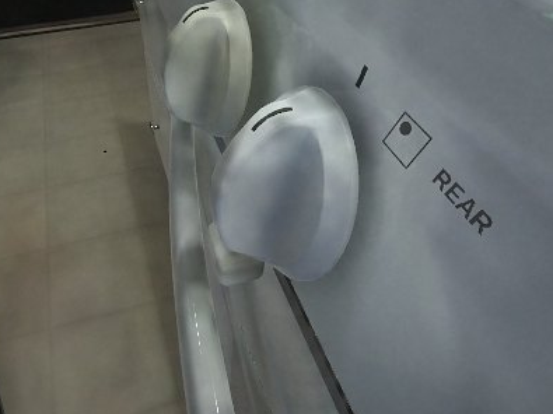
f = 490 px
Query: Distance of the point at (506, 49) relative to the stove knob at (308, 171) in millimeters?
Result: 53 mm.
Query: What is the range offset of the point at (266, 51) behind the point at (410, 336) in millimeters?
Result: 58 mm.
Query: Range to the point at (244, 265) in millimeters?
Result: 173 mm.
Query: I need to know which of the point at (73, 237) and the stove knob at (308, 171) is farther from the camera.
Result: The point at (73, 237).
Query: From where this photo was taken, how far away is the point at (314, 244) in millimeters?
Result: 126 mm.
Query: What is the depth value of the point at (112, 175) in millimeters?
Result: 1378 mm.
Query: What's the distance from my viewpoint to the point at (506, 49) in millimeters?
Result: 88 mm.
